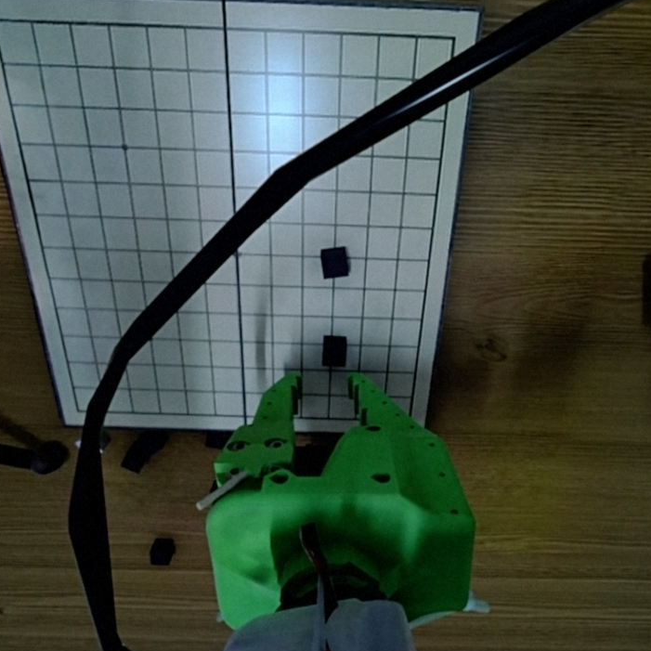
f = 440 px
Which is the more distant of the black cube near (336, 343) and the spot at pixel (130, 630)? Answer: The spot at pixel (130, 630)
What is the distance between the camera and the spot at pixel (439, 153)? Answer: 0.176 m
Say the depth of the spot at pixel (139, 500). Answer: 0.268 m
How far is it from the black cube near (336, 343) over to the spot at pixel (369, 199)? Answer: 0.064 m
Estimate the camera's range to the spot at pixel (541, 111). Answer: 0.183 m
Distance from the spot at pixel (573, 599) to the spot at pixel (496, 409)? Answer: 0.167 m
Which one is more distant from the lens: the spot at pixel (573, 599) or the spot at pixel (369, 199)? Answer: The spot at pixel (573, 599)
